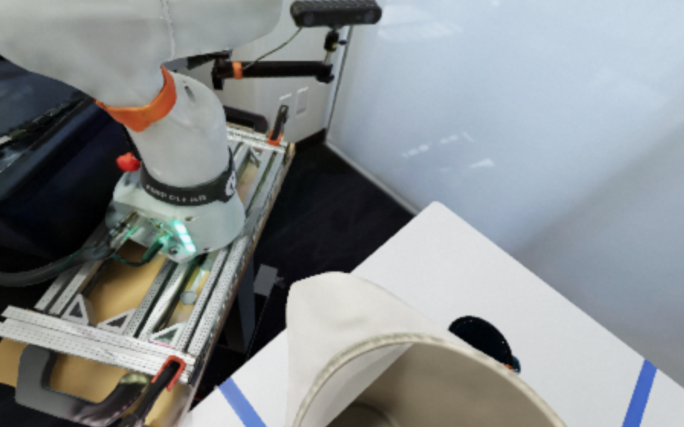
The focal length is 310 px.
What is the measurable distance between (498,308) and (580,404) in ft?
0.63

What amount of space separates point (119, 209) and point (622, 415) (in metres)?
0.91

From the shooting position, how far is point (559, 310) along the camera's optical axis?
26.91 inches

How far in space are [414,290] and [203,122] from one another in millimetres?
487

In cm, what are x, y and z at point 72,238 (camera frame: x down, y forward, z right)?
(4.1, 44.4, -42.6)

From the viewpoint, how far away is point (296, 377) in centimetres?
7.9

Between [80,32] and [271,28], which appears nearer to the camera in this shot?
[80,32]

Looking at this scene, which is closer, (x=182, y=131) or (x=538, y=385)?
(x=182, y=131)

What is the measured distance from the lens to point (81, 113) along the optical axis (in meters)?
0.39

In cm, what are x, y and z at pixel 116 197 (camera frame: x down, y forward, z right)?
(-2.2, 43.7, -34.1)

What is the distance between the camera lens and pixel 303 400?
75mm

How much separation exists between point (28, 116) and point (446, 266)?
0.74m

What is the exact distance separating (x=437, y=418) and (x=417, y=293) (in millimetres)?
515

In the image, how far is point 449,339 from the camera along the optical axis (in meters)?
0.09

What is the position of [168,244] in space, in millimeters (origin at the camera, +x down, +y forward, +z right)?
(52, 468, -280)

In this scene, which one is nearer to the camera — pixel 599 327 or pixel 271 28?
pixel 271 28

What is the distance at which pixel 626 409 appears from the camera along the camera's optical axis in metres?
0.58

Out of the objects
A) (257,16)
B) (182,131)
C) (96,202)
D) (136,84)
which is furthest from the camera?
(96,202)

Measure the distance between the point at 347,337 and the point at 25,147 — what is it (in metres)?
0.49

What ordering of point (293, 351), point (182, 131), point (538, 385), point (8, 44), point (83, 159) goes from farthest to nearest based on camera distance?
point (538, 385) > point (83, 159) > point (182, 131) > point (8, 44) > point (293, 351)

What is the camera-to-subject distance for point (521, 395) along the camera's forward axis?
0.09m

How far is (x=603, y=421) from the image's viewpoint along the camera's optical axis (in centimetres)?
56.0

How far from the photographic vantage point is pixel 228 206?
0.46m
